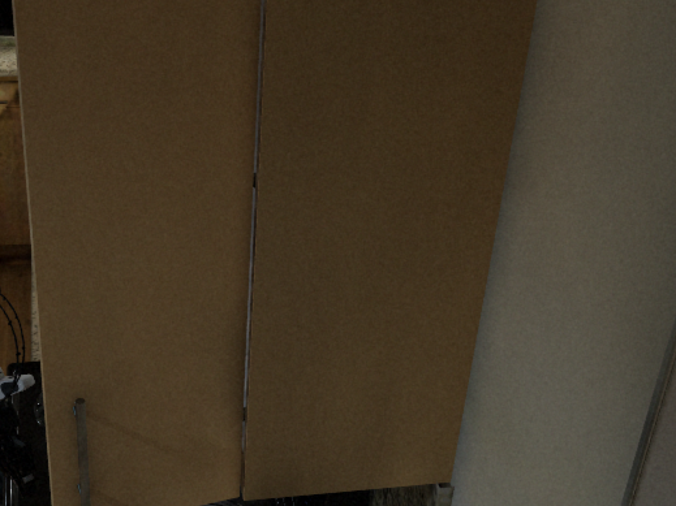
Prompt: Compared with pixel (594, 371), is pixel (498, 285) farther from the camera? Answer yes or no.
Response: Yes.

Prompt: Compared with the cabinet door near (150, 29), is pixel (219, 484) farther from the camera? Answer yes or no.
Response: Yes.

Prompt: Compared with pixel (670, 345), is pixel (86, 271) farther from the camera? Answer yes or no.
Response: Yes.

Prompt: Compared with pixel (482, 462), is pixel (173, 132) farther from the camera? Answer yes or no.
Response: No.

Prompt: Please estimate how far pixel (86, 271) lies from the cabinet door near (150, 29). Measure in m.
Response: About 0.29 metres.

